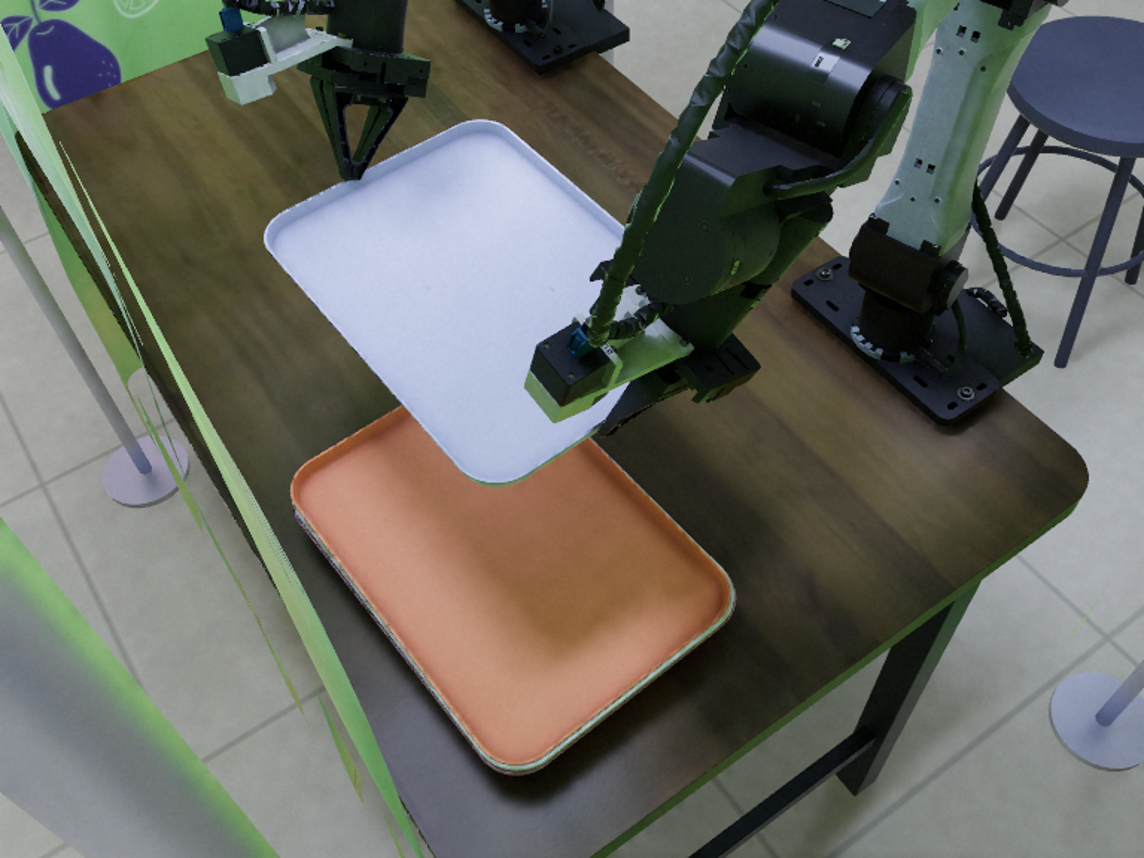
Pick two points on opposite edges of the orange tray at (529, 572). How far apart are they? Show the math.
Actual span ≈ 22.1 cm
Edges: (392, 634), (615, 463)
Span in the image = √((615 - 392)² + (634 - 463)²) = 281 px
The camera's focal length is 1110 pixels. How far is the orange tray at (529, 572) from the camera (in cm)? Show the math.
Distance from the camera = focal length · actual span / span in the image = 1110 · 22.1 / 281 = 87.3 cm
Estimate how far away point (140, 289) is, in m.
1.081
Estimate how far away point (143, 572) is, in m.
1.746
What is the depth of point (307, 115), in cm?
123.7
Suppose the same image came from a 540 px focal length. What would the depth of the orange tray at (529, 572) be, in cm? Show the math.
Distance from the camera = focal length · actual span / span in the image = 540 · 22.1 / 281 = 42.5 cm
